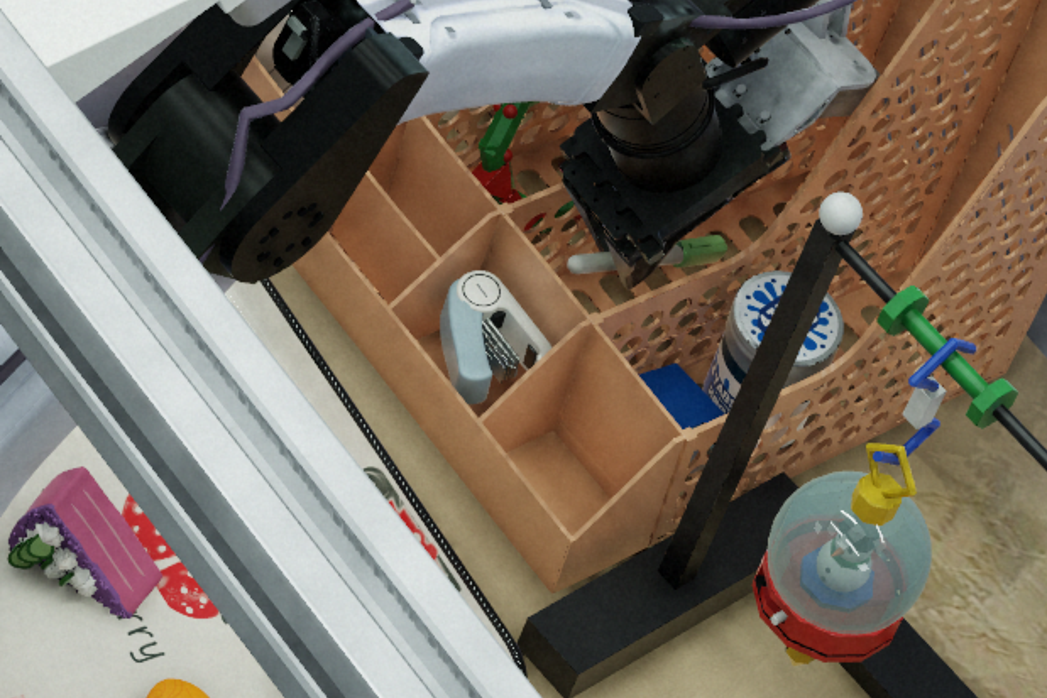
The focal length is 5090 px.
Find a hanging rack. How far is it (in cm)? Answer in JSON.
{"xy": [592, 648], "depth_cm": 253.0}
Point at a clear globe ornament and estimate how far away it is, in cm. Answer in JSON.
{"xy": [882, 543], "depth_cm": 242.0}
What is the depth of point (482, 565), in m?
2.578
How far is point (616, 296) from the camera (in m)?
2.713
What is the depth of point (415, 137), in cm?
264.2
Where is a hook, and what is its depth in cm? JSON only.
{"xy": [924, 391], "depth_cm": 235.5}
